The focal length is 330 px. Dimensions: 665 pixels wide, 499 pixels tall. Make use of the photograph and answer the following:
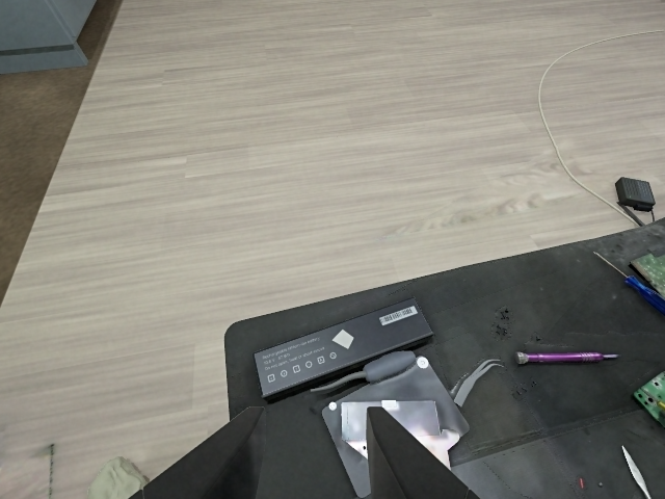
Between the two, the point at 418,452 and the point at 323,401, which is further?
the point at 323,401

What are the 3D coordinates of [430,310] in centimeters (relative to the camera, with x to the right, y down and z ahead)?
(12.5, 7.8, 41.8)

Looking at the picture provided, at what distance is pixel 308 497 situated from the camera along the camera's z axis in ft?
1.038

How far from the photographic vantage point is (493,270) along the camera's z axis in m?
0.447

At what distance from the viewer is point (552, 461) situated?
1.065ft

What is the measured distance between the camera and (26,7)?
3.632 feet

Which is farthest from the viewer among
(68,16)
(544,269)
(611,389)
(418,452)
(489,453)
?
(68,16)

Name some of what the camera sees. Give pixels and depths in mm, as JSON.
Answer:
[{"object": "black power adapter", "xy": [629, 197], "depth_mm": 863}, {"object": "blue handled screwdriver", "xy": [642, 290], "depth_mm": 412}, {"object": "black laptop battery", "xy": [367, 334], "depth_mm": 381}, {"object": "grey curved tweezers", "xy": [475, 375], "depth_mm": 369}]

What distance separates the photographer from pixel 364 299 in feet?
1.407

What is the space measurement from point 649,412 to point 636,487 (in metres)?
0.076

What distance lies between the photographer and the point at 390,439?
68 mm

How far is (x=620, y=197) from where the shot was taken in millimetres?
885

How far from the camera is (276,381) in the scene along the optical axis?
35.5cm

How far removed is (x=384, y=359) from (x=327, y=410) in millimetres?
83

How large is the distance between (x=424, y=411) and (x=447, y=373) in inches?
2.18

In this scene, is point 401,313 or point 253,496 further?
point 401,313

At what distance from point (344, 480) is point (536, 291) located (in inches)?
12.81

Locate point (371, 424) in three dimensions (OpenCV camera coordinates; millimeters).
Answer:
(9, 40, 75)
